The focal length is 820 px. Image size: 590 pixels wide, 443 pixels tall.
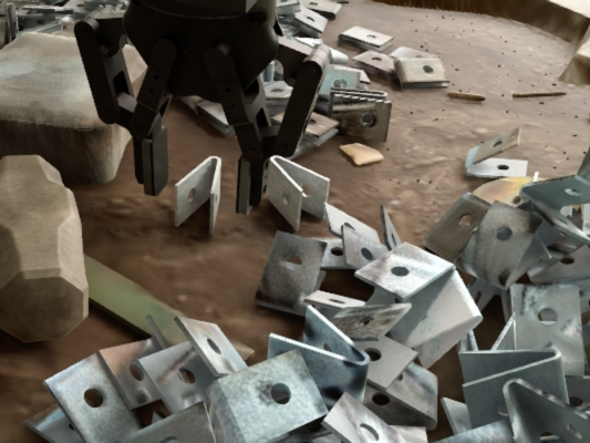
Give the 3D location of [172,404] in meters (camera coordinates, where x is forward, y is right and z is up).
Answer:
(0.325, -0.048, -0.072)

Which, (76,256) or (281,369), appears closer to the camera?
(281,369)

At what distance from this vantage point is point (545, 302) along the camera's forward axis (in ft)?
1.219

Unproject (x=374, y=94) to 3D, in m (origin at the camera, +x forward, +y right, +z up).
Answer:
(0.603, 0.058, 0.093)

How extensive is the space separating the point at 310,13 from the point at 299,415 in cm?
52.5

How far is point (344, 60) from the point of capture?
0.688 metres

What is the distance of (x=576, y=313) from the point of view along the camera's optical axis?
14.39 inches

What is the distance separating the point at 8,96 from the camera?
51.9 centimetres

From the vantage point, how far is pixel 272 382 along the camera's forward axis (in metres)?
0.322

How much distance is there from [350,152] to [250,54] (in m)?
0.175

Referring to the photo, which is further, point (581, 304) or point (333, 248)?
point (333, 248)

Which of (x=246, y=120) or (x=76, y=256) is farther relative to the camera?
(x=246, y=120)

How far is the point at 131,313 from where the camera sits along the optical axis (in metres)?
0.420

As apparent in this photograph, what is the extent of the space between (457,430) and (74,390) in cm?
15.7

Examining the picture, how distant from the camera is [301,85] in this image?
423mm

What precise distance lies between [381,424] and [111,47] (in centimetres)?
25.3

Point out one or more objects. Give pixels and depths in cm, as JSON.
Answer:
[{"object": "grey metal bracket", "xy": [198, 182], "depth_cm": 50.2}, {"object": "hammer", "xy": [20, 251], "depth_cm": 37.8}, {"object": "closed bracket", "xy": [383, 43], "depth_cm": 74.0}, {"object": "open bracket", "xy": [382, 369], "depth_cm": 36.6}]

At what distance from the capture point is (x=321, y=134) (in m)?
0.570
